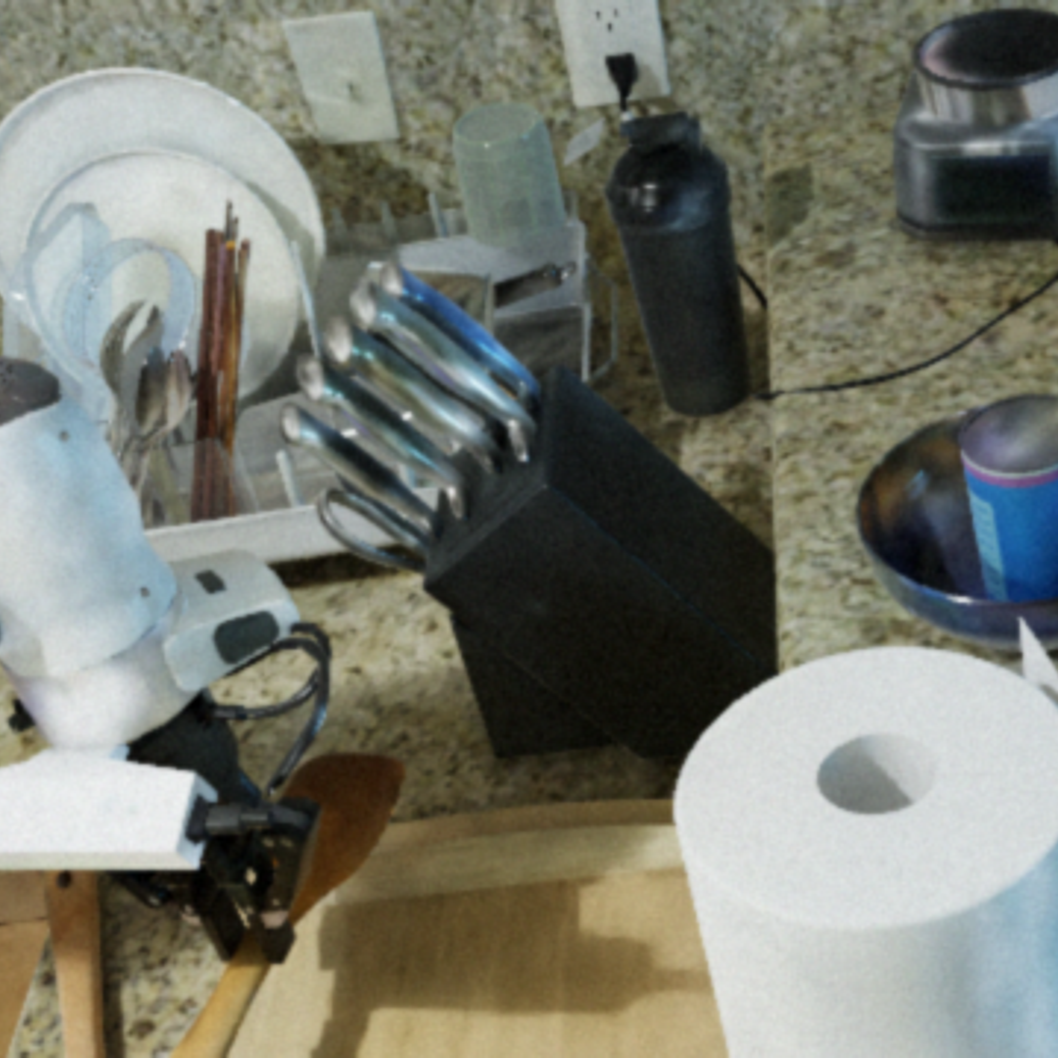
Does the black bottle at [706, 354] fit in 0.03m of space side to side? Yes or no?
=> no
Compare the black bottle at [706, 354] with the paper towel roll at [830, 903]: which one is closer to the camera?
=> the paper towel roll
